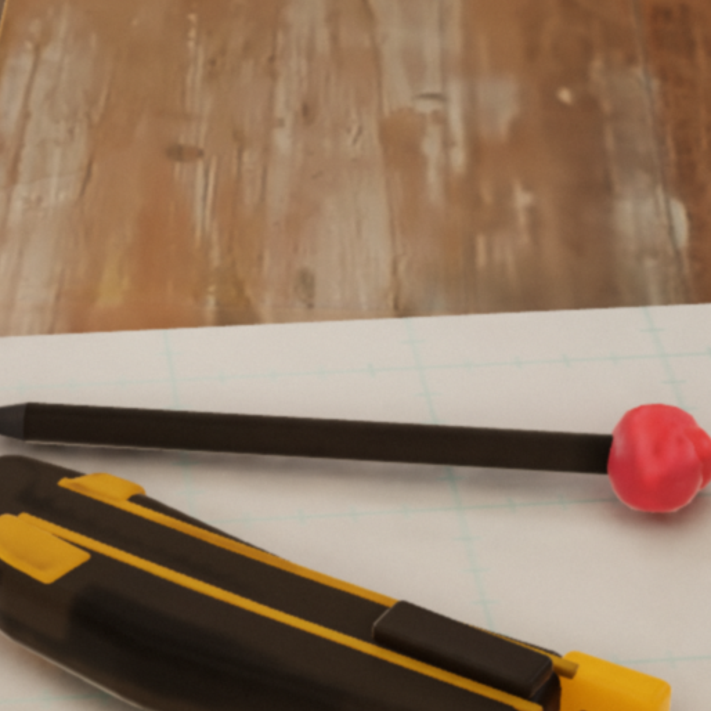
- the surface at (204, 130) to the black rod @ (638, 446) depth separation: 14.1 cm.
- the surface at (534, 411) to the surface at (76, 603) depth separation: 8.7 cm.
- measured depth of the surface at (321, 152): 71.4 cm.
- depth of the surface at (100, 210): 69.0 cm.
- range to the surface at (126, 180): 70.2 cm.
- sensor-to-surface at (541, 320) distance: 64.6 cm.
